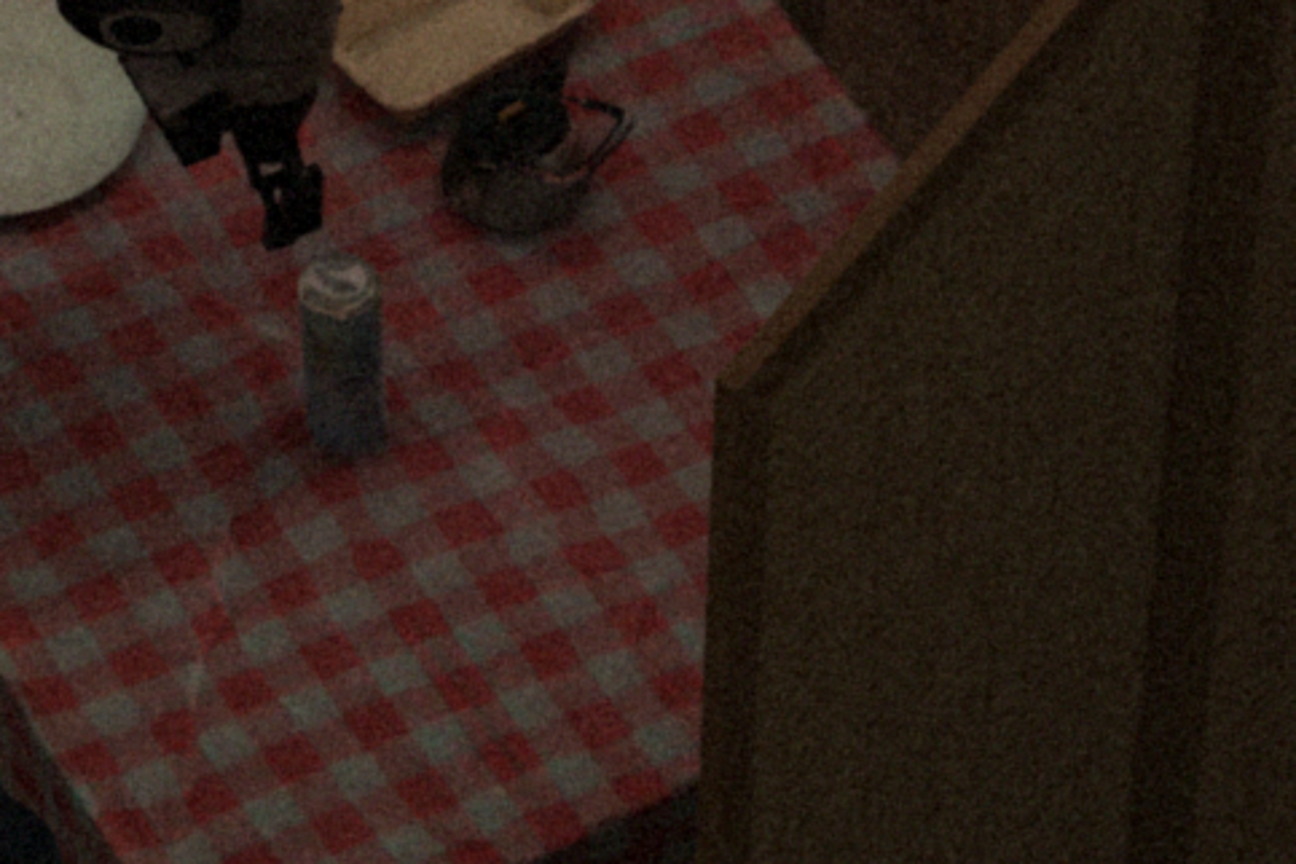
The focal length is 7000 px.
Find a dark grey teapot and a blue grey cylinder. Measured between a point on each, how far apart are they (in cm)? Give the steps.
Dark grey teapot: at (484, 181), depth ≈ 470.3 cm
Blue grey cylinder: at (326, 317), depth ≈ 450.0 cm
Gap in the image plane ≈ 13.6 cm
Depth gap = 470.3 - 450.0 = 20.3 cm
Distance = sqrt(gap in the image plane^2 + depth gap^2) = sqrt(13.6^2 + 20.3^2) = 24.4 cm
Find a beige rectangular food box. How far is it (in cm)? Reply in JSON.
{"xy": [401, 22], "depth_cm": 485.7}
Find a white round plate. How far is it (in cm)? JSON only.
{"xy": [33, 103], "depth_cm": 481.1}
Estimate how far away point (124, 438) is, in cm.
461.6
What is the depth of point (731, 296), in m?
4.688
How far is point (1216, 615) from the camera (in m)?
4.252
